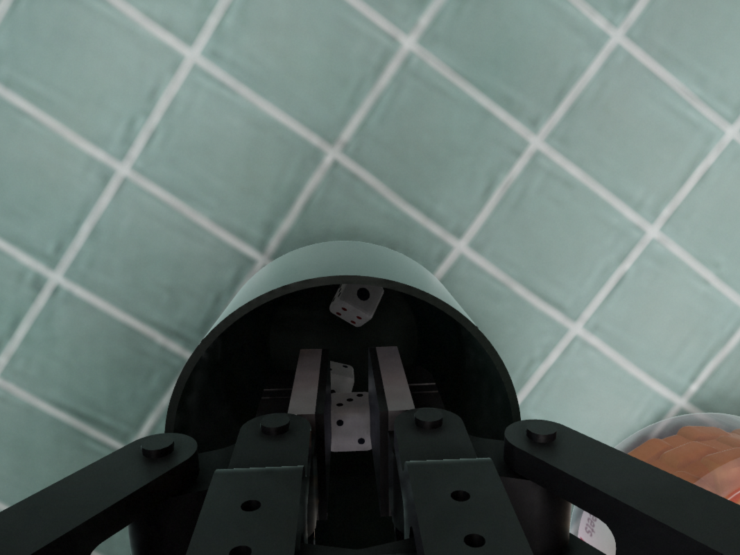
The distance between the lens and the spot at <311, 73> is 19 cm.
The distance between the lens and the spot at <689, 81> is 19 cm.
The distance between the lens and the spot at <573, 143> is 20 cm.
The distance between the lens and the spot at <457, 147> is 20 cm.
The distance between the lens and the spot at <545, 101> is 19 cm.
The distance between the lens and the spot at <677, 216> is 20 cm.
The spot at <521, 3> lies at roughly 19 cm from the camera.
